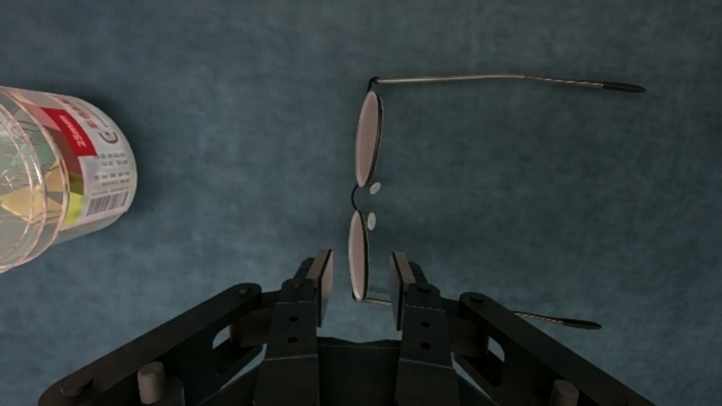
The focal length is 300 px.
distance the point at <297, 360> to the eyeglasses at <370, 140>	109 mm.
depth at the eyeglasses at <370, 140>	149 mm.
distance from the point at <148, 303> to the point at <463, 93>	260 mm.
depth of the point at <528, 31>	176 mm.
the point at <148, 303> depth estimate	215 mm.
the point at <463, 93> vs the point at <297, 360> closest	The point at <297, 360>.
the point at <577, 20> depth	174 mm.
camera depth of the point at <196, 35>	178 mm.
